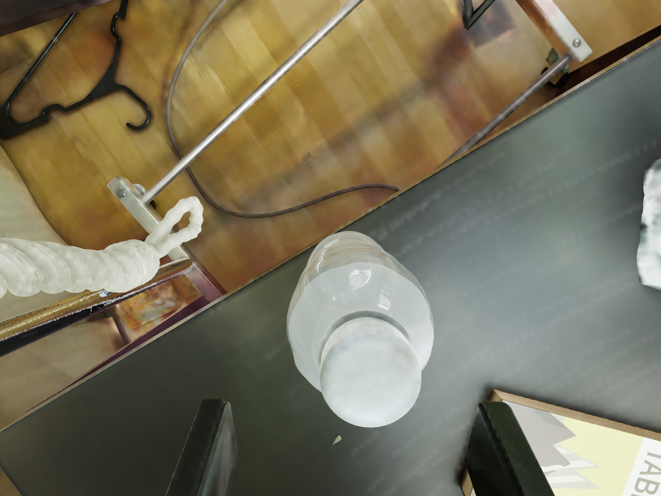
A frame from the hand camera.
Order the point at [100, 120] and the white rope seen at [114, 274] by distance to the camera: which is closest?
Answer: The white rope seen at [114, 274]
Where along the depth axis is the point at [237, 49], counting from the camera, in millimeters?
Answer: Approx. 718 mm
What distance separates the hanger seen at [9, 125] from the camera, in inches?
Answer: Approx. 28.8 in
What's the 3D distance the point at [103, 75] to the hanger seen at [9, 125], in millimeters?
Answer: Approx. 209 mm
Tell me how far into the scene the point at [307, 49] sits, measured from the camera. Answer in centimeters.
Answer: Approx. 60.7 cm
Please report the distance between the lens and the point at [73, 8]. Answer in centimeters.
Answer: Approx. 63.8 cm
